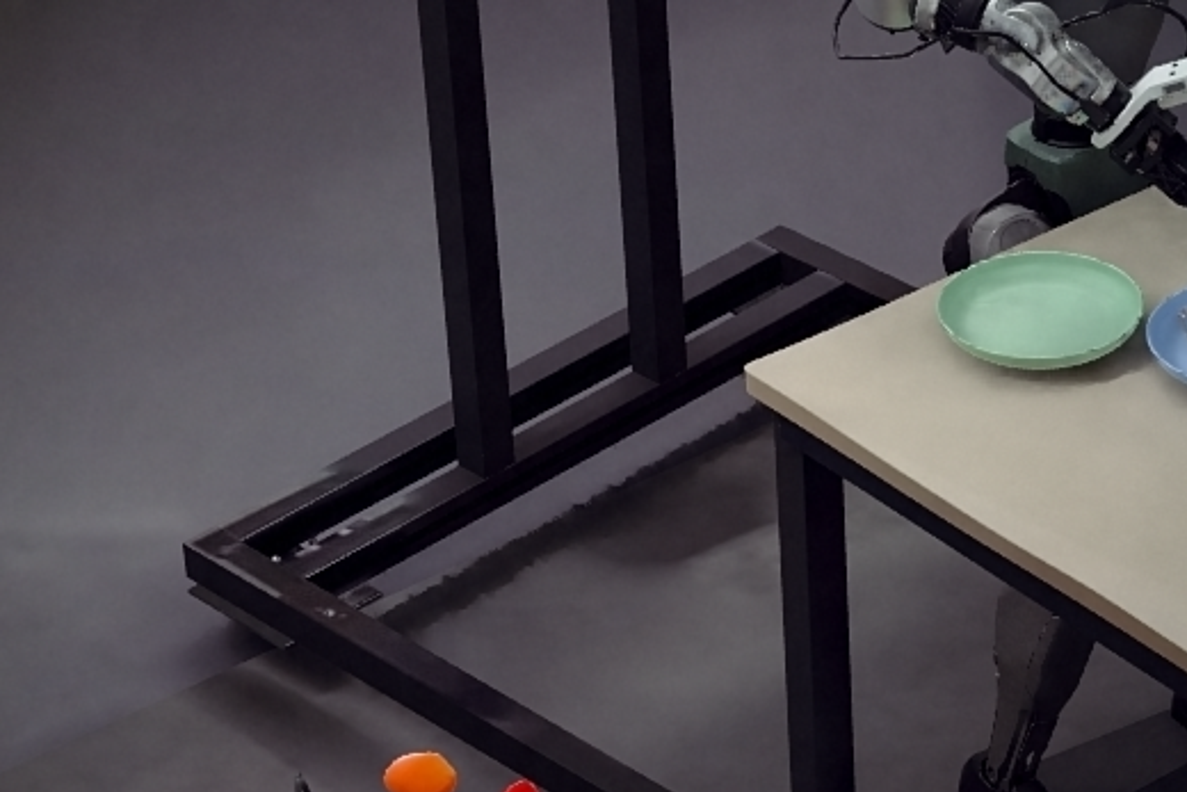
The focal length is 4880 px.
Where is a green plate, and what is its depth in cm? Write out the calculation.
Position in the image: (1055, 297)
Edges: (936, 310), (1143, 310)
Size in the image = 1143 − 936 = 207 px
Real size ≈ 19.0 cm
Depth = focal length × real size / size in the image = 4880 × 19.0 / 207 = 447.9 cm
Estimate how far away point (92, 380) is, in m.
6.034
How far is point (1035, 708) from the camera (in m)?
5.011
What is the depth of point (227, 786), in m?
5.299
